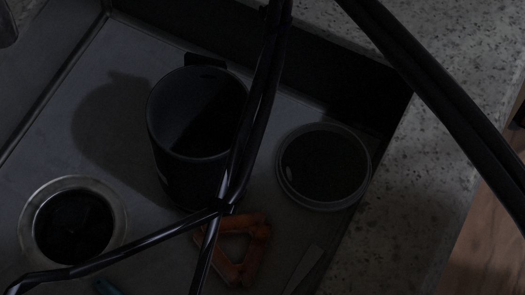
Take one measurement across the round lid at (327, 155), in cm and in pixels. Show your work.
Real span: about 10.8 cm
Endpoints: (302, 207), (343, 126)
Span in pixels = sqrt((343 - 302)^2 + (207 - 126)^2) = 91 px
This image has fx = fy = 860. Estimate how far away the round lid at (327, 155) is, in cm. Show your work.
Depth = focal length * real span / span in pixels = 860 * 10.8 / 91 = 102.1 cm
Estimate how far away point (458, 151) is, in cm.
82.2
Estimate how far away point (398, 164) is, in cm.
81.6
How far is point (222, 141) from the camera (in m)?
0.954
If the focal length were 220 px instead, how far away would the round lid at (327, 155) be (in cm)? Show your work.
Depth = focal length * real span / span in pixels = 220 * 10.8 / 91 = 26.1 cm
